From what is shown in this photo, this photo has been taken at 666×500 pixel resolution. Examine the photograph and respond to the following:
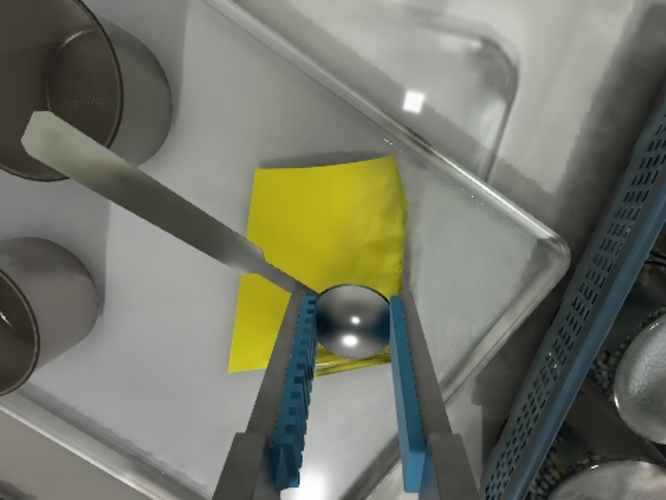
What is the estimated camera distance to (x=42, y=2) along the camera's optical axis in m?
0.186

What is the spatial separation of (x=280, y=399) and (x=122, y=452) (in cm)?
27.6

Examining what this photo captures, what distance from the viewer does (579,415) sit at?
0.677 ft

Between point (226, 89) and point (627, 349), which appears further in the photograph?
point (226, 89)

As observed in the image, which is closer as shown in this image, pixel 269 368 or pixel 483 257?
pixel 269 368

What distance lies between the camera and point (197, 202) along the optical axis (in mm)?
232

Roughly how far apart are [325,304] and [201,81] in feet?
0.561

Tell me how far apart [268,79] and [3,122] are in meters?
0.138

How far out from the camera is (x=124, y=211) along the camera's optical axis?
0.240 metres

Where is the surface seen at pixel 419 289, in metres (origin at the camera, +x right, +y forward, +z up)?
(0.055, 0.225, -0.025)

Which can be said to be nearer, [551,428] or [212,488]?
[551,428]

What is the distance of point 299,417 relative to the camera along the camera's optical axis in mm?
79

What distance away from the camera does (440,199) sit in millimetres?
211

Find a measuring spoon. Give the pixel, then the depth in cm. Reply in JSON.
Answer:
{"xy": [358, 334], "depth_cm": 10.5}

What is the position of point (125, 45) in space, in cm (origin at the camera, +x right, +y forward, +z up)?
(-9.8, 18.1, 9.8)

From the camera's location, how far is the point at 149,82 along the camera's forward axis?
19.2 cm

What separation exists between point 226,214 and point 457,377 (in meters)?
0.178

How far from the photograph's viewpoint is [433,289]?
0.733ft
